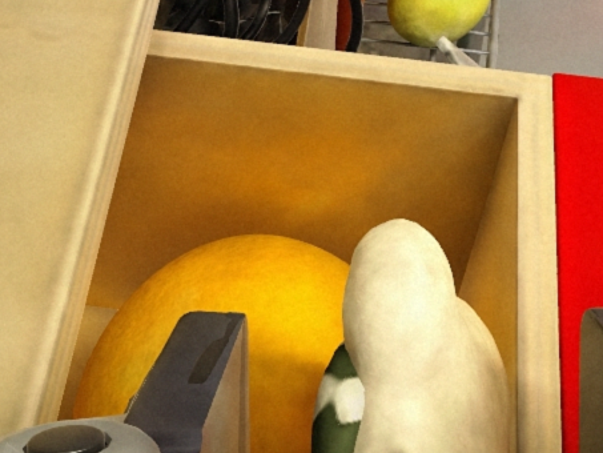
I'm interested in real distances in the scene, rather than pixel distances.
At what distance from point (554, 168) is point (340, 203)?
48mm

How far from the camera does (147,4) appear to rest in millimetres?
146

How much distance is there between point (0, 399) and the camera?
0.358ft

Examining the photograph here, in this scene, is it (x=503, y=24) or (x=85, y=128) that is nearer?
(x=85, y=128)

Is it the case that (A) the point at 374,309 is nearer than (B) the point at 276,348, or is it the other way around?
(A) the point at 374,309

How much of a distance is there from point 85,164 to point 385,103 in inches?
2.06

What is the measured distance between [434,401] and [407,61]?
67mm

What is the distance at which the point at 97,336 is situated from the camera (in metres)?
0.223

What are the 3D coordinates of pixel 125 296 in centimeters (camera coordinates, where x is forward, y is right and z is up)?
(22.1, -3.9, -1.6)

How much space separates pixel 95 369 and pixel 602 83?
9.5 cm

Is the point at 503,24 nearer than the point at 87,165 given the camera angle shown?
No

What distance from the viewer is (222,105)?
16.3 centimetres

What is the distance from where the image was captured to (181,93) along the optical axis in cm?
16.2

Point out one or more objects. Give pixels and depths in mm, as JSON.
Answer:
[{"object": "pale yellow lemon", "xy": [422, 11], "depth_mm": 704}]

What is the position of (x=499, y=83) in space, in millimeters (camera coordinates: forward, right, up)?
(153, 31, 23)

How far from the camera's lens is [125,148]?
176 millimetres

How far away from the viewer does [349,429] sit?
10.5cm

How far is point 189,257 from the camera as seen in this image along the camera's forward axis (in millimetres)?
170
